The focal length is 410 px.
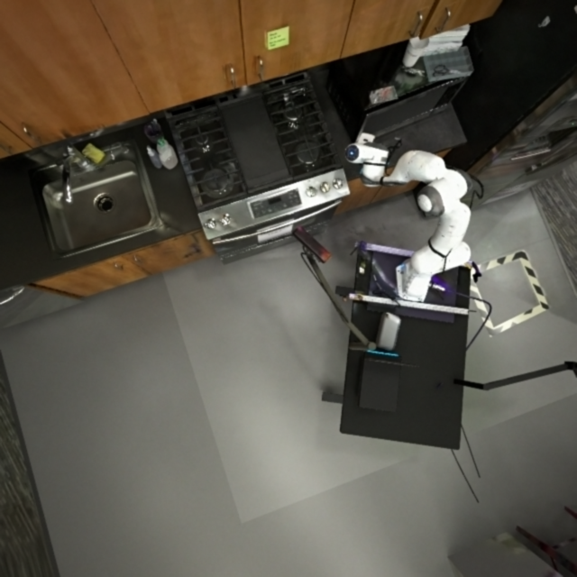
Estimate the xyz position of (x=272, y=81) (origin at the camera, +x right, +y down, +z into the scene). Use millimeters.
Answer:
(-79, -1039, 2054)

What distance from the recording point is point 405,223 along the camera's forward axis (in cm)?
298.5

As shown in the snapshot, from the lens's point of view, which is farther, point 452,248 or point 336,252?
point 336,252

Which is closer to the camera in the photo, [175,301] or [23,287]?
[23,287]

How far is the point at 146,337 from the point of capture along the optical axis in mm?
2789

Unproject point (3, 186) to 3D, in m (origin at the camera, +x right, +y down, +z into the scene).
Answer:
(-1.412, -0.506, 2.023)

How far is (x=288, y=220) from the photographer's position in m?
2.29

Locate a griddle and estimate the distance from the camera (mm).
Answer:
(258, 160), 2006 mm

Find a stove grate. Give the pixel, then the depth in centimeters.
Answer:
[189, 175], 199.0 centimeters

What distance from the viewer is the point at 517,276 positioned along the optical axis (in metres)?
2.97

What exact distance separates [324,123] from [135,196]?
3.464ft

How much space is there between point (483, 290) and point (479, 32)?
1.70m

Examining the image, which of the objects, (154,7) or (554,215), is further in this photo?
(554,215)

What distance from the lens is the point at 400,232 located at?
297.4 centimetres

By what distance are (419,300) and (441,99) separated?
3.286 feet

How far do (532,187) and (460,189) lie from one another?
200.7 centimetres

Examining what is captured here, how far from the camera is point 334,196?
6.730 ft

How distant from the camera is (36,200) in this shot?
2016mm

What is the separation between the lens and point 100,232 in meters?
2.15
